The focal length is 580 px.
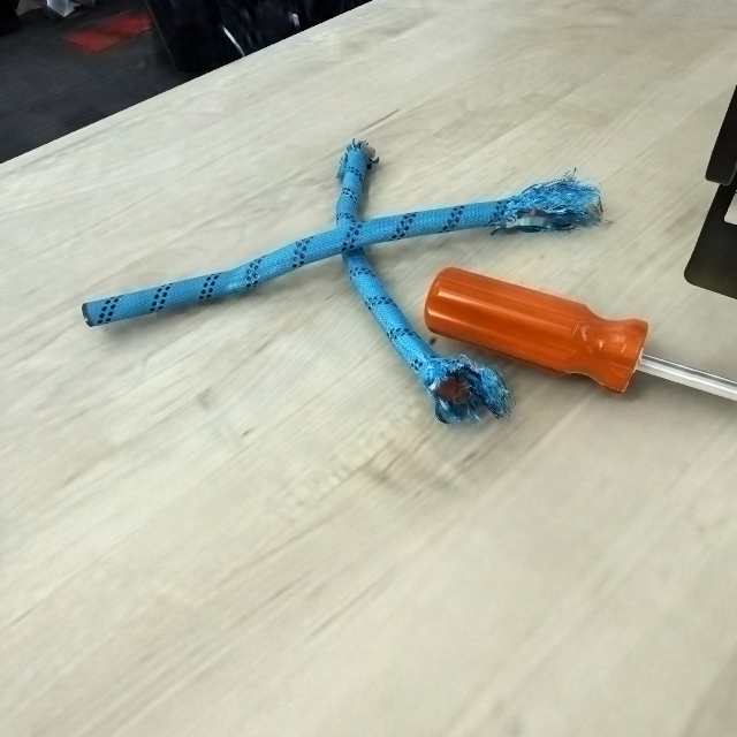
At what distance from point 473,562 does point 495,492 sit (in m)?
0.028

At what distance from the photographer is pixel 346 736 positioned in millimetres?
165

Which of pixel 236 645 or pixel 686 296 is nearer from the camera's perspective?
pixel 236 645

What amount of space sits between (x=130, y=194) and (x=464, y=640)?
0.374 meters

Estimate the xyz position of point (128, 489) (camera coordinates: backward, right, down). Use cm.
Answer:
(-23.6, -9.8, 4.9)

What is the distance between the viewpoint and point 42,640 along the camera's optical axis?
0.649ft

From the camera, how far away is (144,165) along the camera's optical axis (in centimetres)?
44.5

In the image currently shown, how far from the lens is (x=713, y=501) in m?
0.196

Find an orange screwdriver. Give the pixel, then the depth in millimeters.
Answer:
(554,343), 223 millimeters

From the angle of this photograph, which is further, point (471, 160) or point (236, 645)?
point (471, 160)

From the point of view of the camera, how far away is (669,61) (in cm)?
42.9

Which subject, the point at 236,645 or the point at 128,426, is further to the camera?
the point at 128,426

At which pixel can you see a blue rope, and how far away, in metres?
(424,358), 0.235 metres

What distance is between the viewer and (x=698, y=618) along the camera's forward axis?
17.2cm

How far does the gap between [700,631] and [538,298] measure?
0.124 metres

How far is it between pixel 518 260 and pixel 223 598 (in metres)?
0.210

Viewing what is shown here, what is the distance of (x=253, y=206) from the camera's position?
37.7 centimetres

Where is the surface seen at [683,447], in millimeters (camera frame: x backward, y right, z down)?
(-211, 115, 29)

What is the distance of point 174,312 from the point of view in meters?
0.312
